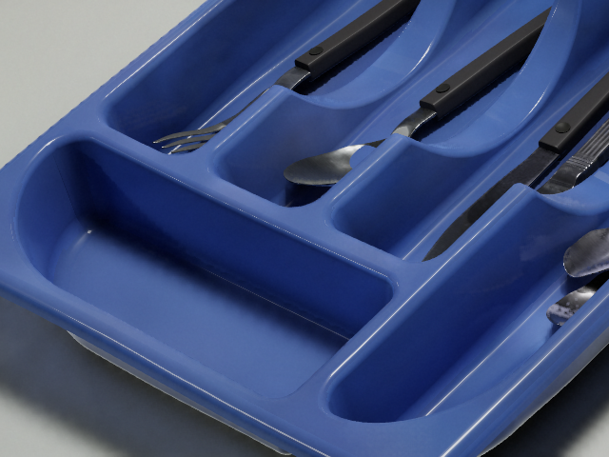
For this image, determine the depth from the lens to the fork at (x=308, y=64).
133cm

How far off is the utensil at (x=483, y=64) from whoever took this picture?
130cm

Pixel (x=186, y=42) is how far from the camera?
131cm

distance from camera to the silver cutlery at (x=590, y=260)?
121cm

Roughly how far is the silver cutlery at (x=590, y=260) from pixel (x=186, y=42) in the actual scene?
22cm

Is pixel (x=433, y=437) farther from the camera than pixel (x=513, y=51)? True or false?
false

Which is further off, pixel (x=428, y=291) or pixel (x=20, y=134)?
pixel (x=20, y=134)

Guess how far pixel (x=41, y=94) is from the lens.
138cm

